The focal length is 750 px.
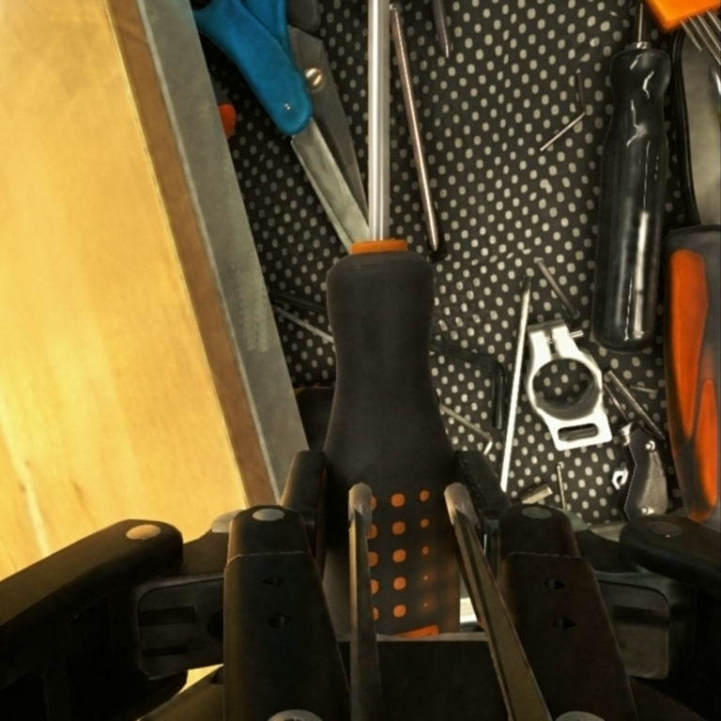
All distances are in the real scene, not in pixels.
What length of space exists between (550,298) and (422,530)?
0.179 meters

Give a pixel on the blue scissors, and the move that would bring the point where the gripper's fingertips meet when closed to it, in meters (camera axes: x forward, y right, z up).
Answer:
(246,35), offset (0.126, -0.051, 0.157)

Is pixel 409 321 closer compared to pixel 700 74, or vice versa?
pixel 409 321

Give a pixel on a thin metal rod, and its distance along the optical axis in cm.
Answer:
[505,447], 32.0 cm

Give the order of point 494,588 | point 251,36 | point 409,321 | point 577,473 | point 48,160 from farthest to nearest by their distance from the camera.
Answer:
point 577,473 → point 251,36 → point 48,160 → point 409,321 → point 494,588

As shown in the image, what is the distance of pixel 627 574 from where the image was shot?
11.3 cm

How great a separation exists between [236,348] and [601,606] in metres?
0.165

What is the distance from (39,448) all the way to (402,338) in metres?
0.138

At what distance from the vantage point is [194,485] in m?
0.223

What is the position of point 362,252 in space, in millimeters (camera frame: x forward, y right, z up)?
(154, 0, 22)

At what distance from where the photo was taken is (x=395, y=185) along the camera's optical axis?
1.029 feet

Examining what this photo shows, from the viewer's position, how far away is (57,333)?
22.3cm

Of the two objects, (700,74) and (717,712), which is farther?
(700,74)

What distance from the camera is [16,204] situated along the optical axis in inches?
8.57

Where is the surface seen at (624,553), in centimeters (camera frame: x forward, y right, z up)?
(11.5, 4.1, -3.0)

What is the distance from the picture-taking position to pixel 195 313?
214 mm

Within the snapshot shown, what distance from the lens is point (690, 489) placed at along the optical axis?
28.5 cm

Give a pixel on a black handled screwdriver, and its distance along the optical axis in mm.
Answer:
(627,299), 279 mm

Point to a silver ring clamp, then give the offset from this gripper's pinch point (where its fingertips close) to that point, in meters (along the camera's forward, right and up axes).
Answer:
(566, 417), offset (0.138, 0.078, 0.006)

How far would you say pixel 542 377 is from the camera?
0.316 m

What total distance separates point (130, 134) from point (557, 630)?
177 mm
